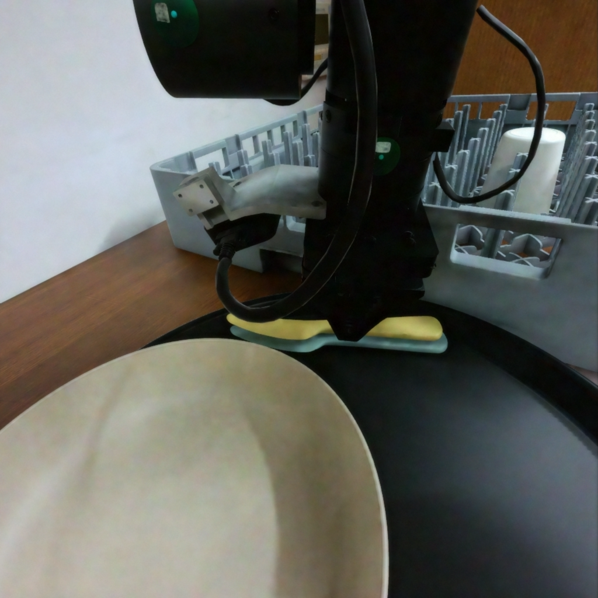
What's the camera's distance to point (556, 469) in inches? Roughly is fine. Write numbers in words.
Seven inches
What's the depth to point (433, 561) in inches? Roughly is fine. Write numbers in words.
Six inches
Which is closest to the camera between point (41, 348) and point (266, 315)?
Point (266, 315)
